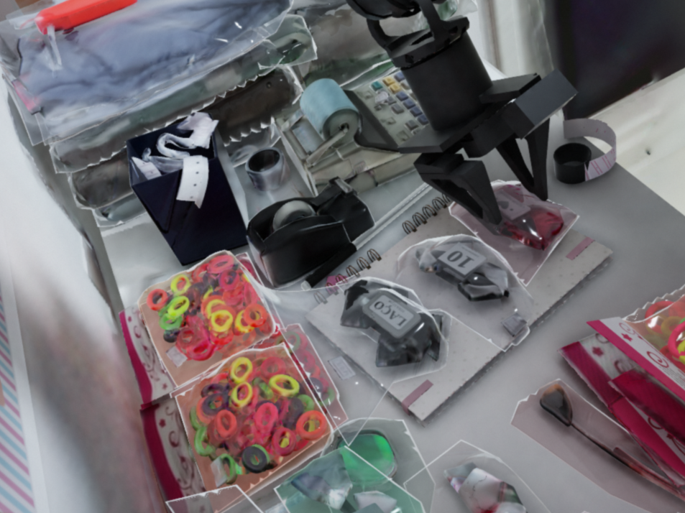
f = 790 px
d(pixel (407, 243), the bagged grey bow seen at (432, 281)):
8 centimeters.
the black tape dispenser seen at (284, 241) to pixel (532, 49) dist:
113 centimeters.
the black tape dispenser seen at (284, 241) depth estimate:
67 centimeters.
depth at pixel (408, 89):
82 centimeters.
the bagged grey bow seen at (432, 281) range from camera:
61 centimeters.
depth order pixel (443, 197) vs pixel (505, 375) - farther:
Pixel (443, 197).
